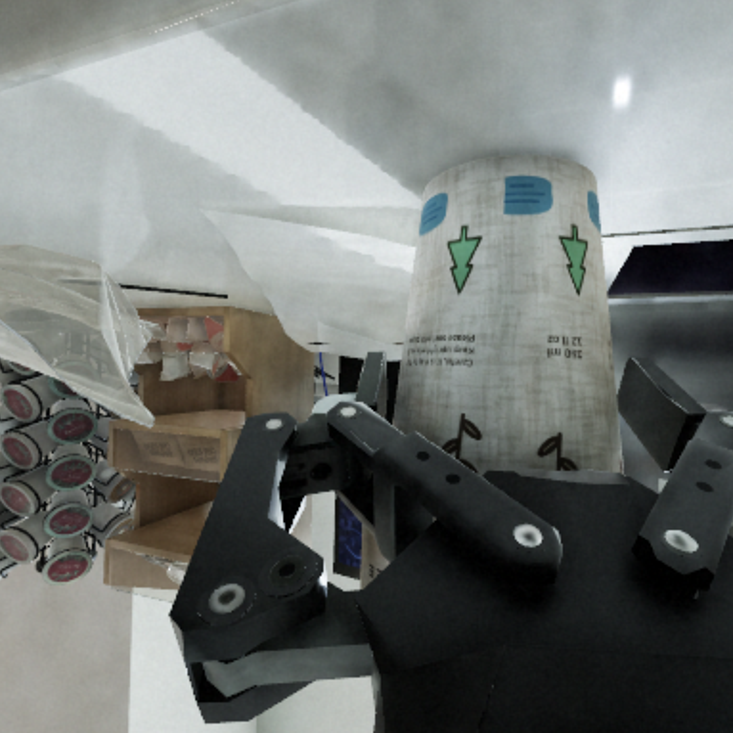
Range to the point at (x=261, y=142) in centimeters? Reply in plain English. Around 12.8 cm.
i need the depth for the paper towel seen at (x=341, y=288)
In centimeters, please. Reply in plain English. About 32.3 cm from the camera.
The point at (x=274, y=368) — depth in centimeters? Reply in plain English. It's roughly 53.6 cm from the lens.
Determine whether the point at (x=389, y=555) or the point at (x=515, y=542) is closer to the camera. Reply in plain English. Looks like the point at (x=515, y=542).
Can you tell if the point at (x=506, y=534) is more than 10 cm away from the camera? No
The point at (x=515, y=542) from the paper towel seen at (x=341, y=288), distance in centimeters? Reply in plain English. Straight line: 27.0 cm.
